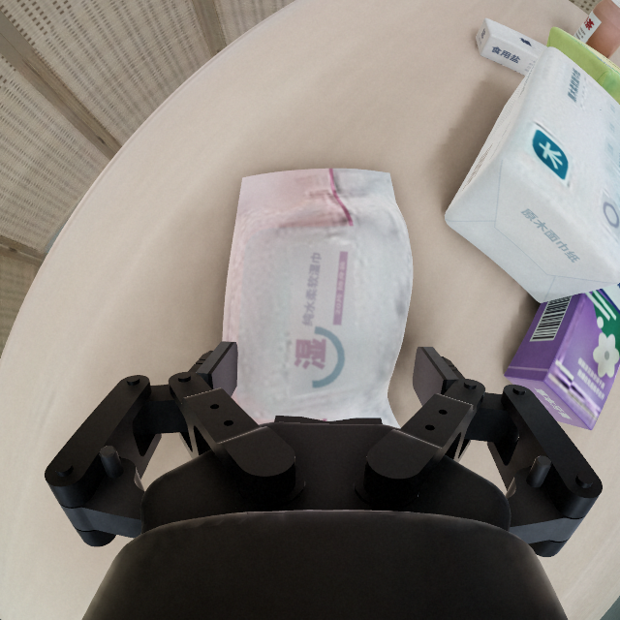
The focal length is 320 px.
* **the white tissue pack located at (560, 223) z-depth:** 4.4 in
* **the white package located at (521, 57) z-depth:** 7.1 in
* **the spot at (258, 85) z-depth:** 7.8 in
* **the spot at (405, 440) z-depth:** 2.5 in
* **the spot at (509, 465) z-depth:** 3.2 in
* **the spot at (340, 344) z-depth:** 5.7 in
